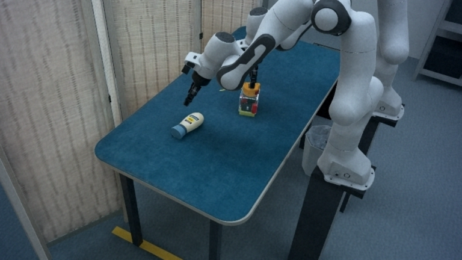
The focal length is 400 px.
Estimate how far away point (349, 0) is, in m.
1.233
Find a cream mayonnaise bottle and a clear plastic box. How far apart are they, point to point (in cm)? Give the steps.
Cream mayonnaise bottle: pixel (197, 120), depth ≈ 171.7 cm
Clear plastic box: pixel (250, 107), depth ≈ 179.4 cm
Offset in the image plane ≈ 24.3 cm
Depth offset = 179.4 - 171.7 = 7.7 cm
Distance = √(offset in the image plane² + depth offset²) = √(24.3² + 7.7²) = 25.5 cm
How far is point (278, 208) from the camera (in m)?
2.338
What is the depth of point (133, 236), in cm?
204.7
